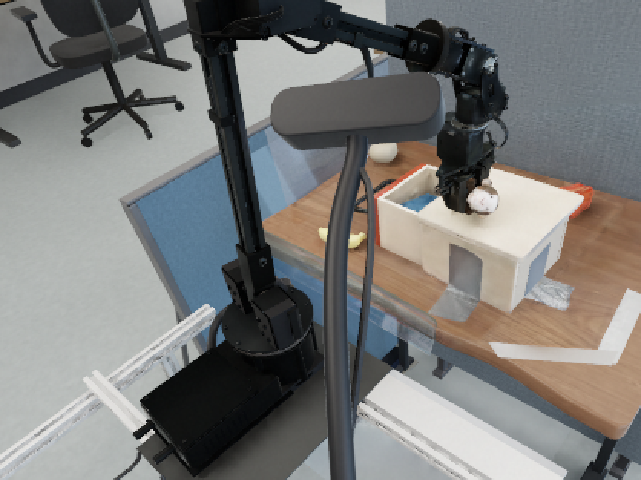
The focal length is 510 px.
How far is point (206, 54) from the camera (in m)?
0.357
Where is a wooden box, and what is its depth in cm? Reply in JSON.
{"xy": [509, 233], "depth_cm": 60.7}
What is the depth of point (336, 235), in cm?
25.9
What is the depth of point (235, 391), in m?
0.522
